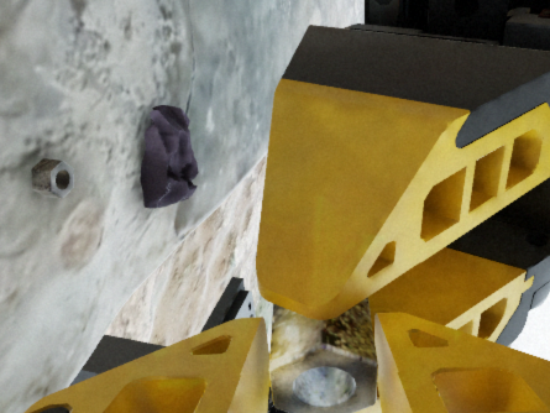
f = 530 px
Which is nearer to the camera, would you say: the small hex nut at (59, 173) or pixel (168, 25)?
The small hex nut at (59, 173)
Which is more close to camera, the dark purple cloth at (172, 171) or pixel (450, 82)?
Pixel (450, 82)
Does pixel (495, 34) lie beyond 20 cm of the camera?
No
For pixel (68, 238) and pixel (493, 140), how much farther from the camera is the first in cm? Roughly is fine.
22 cm
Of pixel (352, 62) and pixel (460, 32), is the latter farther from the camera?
Yes
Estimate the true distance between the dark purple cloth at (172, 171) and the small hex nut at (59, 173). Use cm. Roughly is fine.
11 cm
